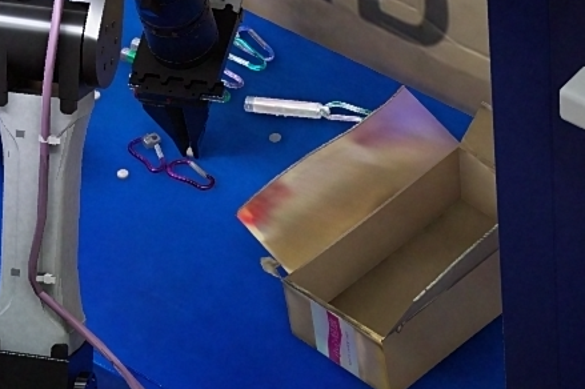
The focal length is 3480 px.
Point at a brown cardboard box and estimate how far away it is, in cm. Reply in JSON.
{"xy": [417, 259], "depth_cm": 277.1}
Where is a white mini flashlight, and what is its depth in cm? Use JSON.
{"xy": [307, 109], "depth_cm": 290.4}
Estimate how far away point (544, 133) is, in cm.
210.7
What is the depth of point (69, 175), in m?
2.497
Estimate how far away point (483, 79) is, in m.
2.866
